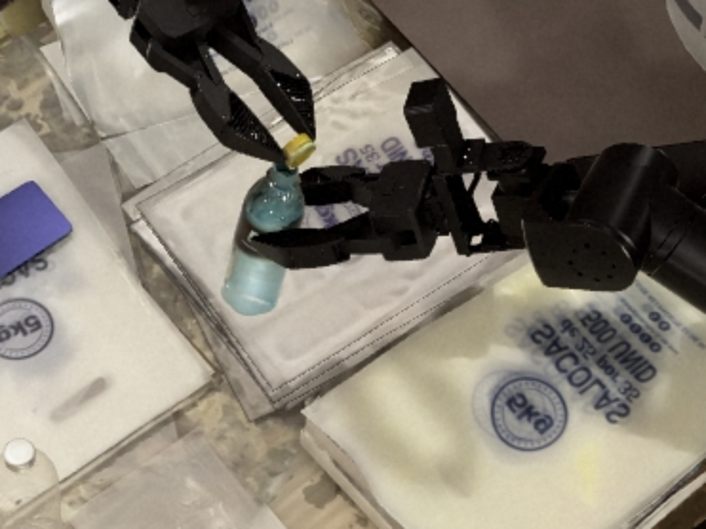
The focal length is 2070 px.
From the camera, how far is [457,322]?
1972 millimetres

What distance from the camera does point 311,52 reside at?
224.3 cm

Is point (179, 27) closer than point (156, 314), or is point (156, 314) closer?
point (179, 27)

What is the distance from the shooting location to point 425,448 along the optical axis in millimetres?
1914

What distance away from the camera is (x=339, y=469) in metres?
1.98

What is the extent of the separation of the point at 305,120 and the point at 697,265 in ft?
1.20

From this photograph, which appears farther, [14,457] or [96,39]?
[96,39]

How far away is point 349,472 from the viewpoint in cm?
197.2

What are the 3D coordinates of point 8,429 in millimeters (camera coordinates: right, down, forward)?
(-333, 159, 1995)

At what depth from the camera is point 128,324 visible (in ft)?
6.77

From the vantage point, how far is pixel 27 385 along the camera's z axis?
2020 mm

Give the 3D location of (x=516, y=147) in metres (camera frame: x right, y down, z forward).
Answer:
(0.142, -0.102, 1.814)

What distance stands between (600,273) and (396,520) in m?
0.31

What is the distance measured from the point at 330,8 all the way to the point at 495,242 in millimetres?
490

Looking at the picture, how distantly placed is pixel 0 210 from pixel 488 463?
571 millimetres

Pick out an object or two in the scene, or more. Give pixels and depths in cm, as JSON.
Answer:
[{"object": "flat clear plastic packet", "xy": [202, 512], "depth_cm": 197.9}, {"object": "blue bottle", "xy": [240, 292], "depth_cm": 196.3}]

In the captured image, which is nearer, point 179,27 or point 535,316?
point 179,27

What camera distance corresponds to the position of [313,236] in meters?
1.87
